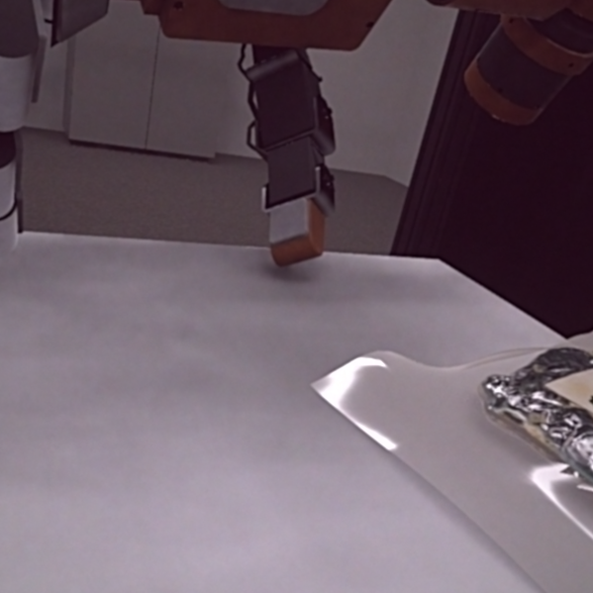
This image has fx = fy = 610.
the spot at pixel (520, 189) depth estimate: 172.2 centimetres
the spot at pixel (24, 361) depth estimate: 20.4 centimetres
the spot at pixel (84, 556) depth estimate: 13.7 centimetres
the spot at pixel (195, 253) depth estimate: 34.1 centimetres
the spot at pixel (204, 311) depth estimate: 27.3 centimetres
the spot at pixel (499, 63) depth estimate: 43.9 centimetres
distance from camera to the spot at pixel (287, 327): 27.6 centimetres
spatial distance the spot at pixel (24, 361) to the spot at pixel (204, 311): 8.6 centimetres
